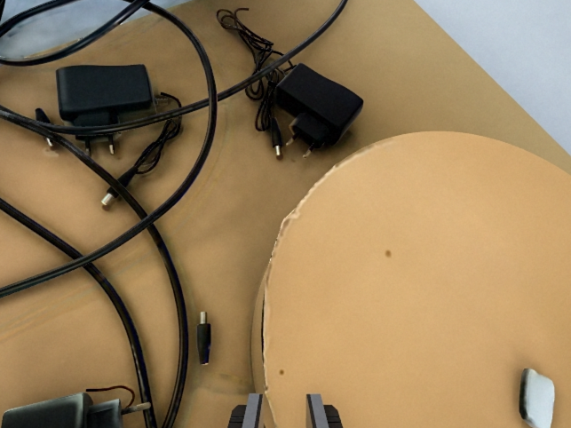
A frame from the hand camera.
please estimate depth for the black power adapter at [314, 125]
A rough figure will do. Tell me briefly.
Depth: 14 inches.
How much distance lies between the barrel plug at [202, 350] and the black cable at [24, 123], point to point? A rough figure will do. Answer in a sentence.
It's about 9 inches.
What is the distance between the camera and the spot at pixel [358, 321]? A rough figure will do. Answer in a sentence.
It's roughly 10 inches from the lens.
